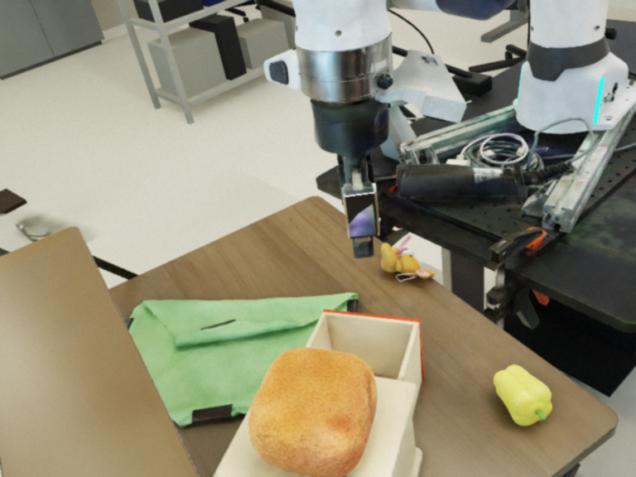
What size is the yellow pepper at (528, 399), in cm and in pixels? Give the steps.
True size ≈ 7.0 cm
Edges: (507, 366), (541, 420)
Size in the image = sqrt((541 - 507)^2 + (420 - 366)^2) = 64 px
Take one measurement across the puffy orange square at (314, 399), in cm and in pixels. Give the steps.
True size ≈ 10.4 cm
Edges: (298, 474), (326, 349)
Size in the image = sqrt((326 - 298)^2 + (474 - 349)^2) = 128 px
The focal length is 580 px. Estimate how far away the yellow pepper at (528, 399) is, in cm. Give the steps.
Distance = focal length * true size / size in the image = 580 * 7.0 / 64 = 63.4 cm
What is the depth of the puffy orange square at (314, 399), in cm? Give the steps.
Distance = focal length * true size / size in the image = 580 * 10.4 / 128 = 47.1 cm
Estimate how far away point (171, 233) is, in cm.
235.3
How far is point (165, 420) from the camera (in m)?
0.532
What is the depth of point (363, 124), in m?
0.536
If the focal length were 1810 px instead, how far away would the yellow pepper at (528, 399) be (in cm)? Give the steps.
Distance = focal length * true size / size in the image = 1810 * 7.0 / 64 = 198.0 cm
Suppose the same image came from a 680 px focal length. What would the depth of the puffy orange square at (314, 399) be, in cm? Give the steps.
Distance = focal length * true size / size in the image = 680 * 10.4 / 128 = 55.2 cm
